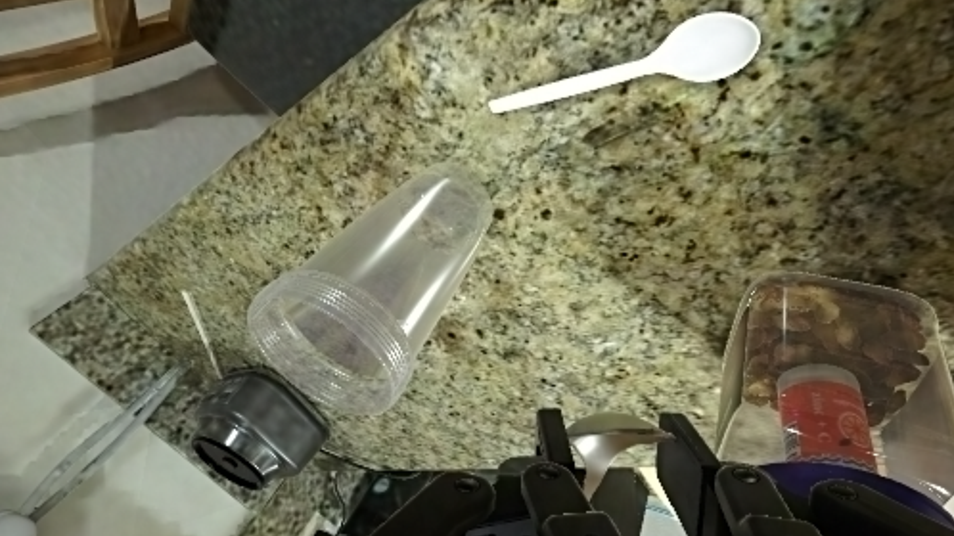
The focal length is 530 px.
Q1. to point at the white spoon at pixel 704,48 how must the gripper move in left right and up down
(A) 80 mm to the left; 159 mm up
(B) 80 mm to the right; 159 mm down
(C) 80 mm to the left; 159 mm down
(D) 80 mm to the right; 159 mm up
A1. (D) 80 mm to the right; 159 mm up

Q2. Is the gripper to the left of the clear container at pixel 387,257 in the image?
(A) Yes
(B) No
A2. (B) No

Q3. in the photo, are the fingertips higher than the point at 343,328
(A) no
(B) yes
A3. (A) no

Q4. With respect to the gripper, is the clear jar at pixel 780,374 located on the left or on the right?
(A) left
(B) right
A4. (B) right

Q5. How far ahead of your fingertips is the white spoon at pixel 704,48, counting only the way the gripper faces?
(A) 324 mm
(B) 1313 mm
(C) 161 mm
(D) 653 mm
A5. (C) 161 mm

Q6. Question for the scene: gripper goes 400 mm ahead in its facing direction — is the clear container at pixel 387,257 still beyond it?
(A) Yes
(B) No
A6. (B) No

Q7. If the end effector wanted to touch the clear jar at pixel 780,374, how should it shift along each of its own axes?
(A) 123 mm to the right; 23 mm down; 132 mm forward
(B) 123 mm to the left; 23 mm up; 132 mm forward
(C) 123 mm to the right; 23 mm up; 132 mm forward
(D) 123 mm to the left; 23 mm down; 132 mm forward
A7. (A) 123 mm to the right; 23 mm down; 132 mm forward

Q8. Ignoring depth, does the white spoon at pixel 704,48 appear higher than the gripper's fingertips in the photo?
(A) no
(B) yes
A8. (B) yes

